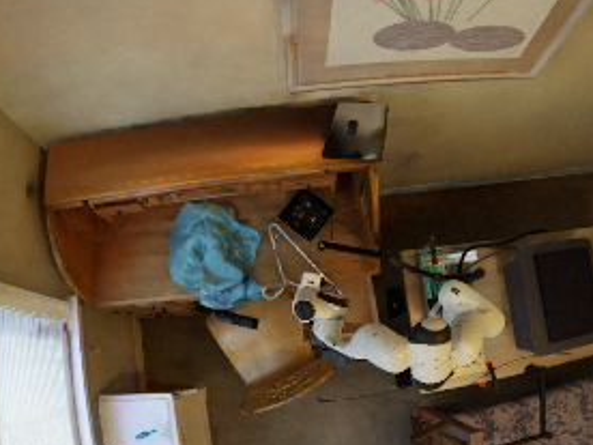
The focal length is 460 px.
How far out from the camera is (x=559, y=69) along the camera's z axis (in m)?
1.537

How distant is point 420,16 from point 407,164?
1248 mm

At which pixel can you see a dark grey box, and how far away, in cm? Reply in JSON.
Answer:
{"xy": [555, 278], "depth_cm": 159.0}

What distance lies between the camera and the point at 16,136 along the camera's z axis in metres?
1.499

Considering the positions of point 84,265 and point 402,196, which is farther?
point 402,196

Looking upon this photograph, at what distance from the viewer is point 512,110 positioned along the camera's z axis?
1.862m

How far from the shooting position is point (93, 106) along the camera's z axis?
1.498 m

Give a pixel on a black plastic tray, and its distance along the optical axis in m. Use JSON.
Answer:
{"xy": [291, 207], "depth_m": 1.933}

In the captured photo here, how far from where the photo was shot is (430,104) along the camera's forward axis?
69.51 inches

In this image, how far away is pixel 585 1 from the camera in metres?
1.082

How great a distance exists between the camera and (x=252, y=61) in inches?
54.84

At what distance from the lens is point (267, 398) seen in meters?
1.782

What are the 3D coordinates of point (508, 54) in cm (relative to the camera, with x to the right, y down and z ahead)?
(71.1, -57.8, 138.2)

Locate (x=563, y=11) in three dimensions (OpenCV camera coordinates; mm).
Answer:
(811, -661, 1149)

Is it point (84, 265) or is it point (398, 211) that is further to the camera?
point (398, 211)

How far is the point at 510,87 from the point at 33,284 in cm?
201.1

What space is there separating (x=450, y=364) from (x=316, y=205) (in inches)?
37.63

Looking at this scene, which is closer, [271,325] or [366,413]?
[271,325]

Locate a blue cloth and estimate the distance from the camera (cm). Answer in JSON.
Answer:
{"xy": [209, 252], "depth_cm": 184.6}

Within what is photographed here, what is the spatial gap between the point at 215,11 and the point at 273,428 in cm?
214.0
